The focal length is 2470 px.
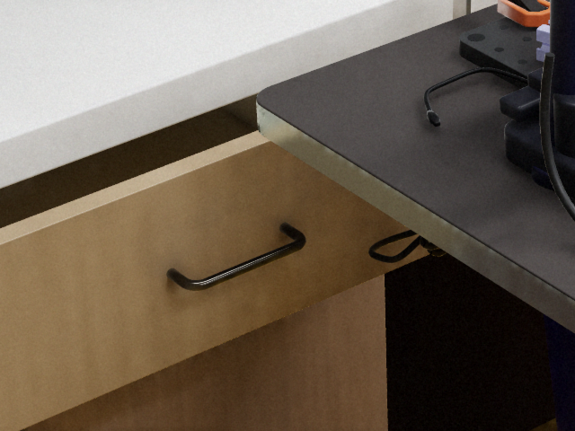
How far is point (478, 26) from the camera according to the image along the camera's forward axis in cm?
179.3

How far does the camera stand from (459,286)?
2705 millimetres

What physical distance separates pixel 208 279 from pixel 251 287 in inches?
3.05

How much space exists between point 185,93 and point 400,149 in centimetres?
22.6

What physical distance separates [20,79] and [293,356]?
372 millimetres

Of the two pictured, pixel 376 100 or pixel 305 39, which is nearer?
pixel 376 100

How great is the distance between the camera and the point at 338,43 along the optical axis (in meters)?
1.873

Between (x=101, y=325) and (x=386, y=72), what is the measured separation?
272mm

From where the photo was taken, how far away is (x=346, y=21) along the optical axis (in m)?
1.869

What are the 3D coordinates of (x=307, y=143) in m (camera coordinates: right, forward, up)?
(0.014, 1.666, 0.049)

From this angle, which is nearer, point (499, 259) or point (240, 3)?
point (499, 259)

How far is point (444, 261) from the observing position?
2674 mm

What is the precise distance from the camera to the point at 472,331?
274.7 cm

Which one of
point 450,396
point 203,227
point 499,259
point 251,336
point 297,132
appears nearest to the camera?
point 499,259

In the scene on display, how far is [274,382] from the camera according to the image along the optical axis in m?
2.022

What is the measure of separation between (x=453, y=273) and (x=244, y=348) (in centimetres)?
73.7

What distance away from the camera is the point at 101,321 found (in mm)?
1759

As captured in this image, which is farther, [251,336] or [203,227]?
[251,336]

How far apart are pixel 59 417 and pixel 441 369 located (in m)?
0.914

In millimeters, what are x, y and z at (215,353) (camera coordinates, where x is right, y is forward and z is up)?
(-58, 1968, -110)

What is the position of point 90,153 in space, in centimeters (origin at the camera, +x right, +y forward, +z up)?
(-14.1, 176.8, 4.4)

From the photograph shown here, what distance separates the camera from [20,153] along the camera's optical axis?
5.676 feet

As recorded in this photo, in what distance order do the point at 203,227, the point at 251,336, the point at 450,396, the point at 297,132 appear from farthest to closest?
the point at 450,396
the point at 251,336
the point at 203,227
the point at 297,132
